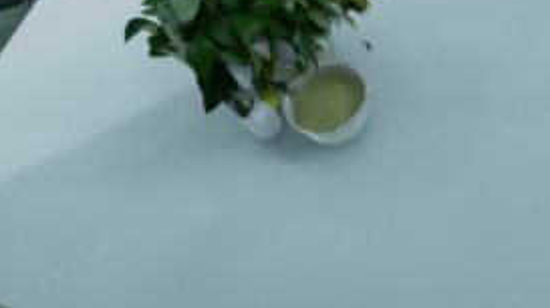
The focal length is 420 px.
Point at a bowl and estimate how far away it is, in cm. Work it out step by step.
Location: (333, 69)
Endpoints: (326, 62), (326, 144)
Span in pixels = 144 - 62 = 82 px
Real span ~ 16.5 cm
Distance from the camera = focal length * real span / span in pixels = 420 * 16.5 / 82 = 84.5 cm
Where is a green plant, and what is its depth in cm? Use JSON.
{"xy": [228, 43], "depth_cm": 67.3}
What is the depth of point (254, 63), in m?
0.69
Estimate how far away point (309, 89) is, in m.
0.85
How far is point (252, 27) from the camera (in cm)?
66.1
